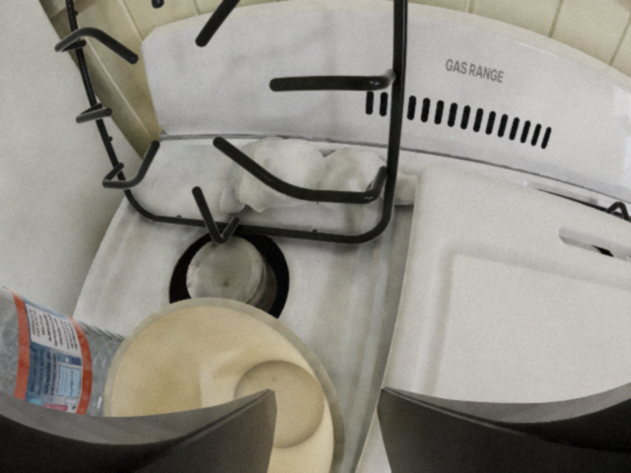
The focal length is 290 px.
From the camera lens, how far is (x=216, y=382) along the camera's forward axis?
14.6cm

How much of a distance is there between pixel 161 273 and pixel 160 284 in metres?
0.010

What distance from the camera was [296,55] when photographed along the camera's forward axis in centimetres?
18.9

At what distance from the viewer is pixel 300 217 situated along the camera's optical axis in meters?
0.233

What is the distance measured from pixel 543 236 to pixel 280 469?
194 millimetres

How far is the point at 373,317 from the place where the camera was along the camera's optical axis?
6.76 inches

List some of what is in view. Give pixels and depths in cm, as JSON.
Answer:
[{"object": "black stove grate", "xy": [329, 82], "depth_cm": 10.5}]

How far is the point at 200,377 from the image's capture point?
13.1 centimetres

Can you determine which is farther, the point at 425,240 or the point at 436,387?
the point at 425,240

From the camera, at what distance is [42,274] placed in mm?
186

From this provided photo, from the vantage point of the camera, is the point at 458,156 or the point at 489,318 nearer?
the point at 489,318

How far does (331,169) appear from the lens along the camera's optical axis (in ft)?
0.691

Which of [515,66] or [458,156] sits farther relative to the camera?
[458,156]

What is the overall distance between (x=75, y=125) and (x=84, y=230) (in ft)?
0.365

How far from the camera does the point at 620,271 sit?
111 millimetres

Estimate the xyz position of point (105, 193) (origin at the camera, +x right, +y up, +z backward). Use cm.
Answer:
(-23.9, 4.9, -26.3)

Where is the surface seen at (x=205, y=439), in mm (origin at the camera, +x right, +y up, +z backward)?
(-15, -28, -30)

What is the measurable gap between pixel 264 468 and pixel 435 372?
8.4cm
